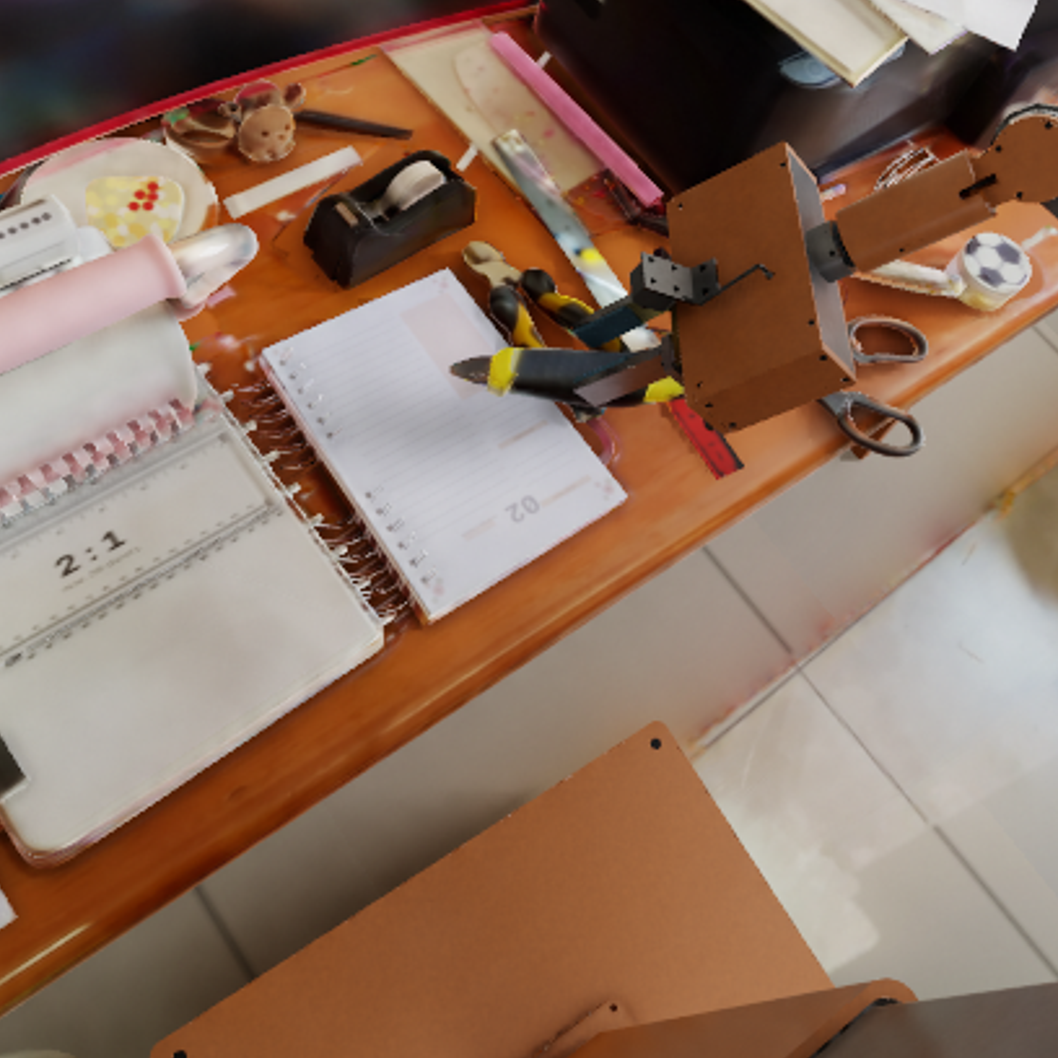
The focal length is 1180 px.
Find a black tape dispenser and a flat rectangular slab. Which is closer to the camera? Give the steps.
Black tape dispenser: at (353, 226), depth ≈ 80.0 cm
Flat rectangular slab: at (483, 81), depth ≈ 95.3 cm
Compare the depths: 80.0 < 95.3
Closer: black tape dispenser
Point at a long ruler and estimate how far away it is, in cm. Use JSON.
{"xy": [597, 278], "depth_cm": 88.2}
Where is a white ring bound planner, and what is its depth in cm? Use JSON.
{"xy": [405, 475], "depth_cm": 75.4}
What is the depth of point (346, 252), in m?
0.808
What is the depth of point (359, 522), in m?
0.743
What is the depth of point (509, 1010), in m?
1.093
